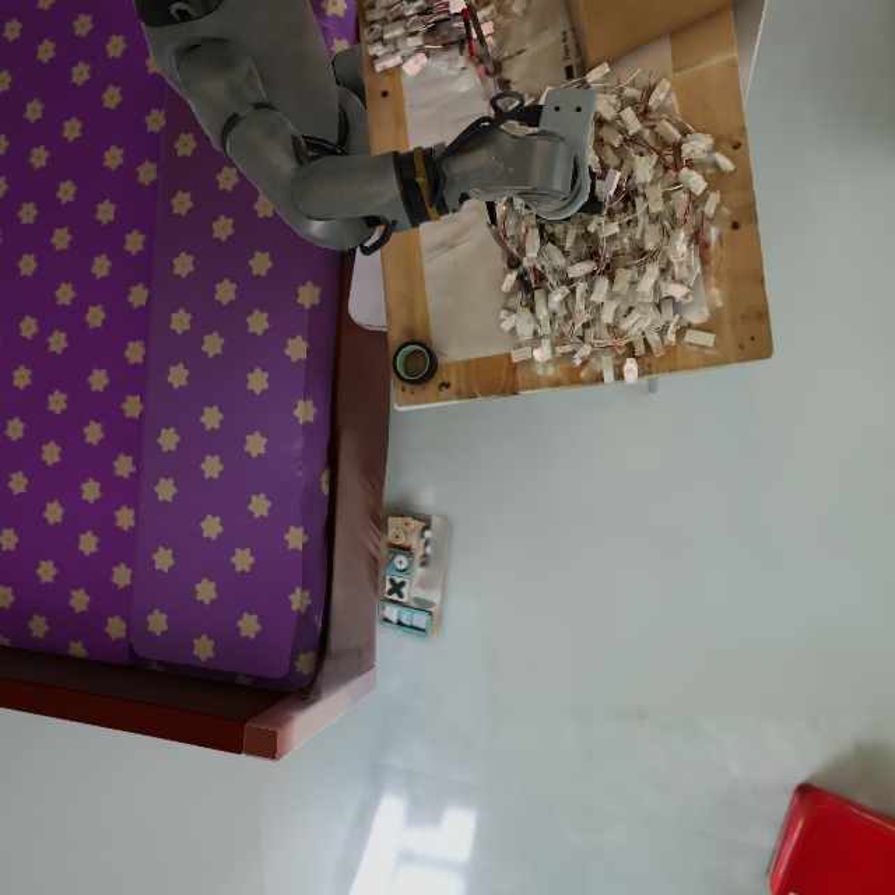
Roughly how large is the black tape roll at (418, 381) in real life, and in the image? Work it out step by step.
Physical size ≈ 5.6 cm
Edge pixels: (398, 347), (430, 378)
Size in the image = √((430 − 398)² + (378 − 347)²) = 45 px
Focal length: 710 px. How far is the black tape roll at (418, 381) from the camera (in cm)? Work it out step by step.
Depth = focal length × physical size / size in the image = 710 × 5.6 / 45 = 88.4 cm
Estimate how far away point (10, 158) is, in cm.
152.8
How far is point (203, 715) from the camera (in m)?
1.24
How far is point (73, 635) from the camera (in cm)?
144.1
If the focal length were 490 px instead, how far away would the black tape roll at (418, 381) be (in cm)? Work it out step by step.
Depth = focal length × physical size / size in the image = 490 × 5.6 / 45 = 61.0 cm
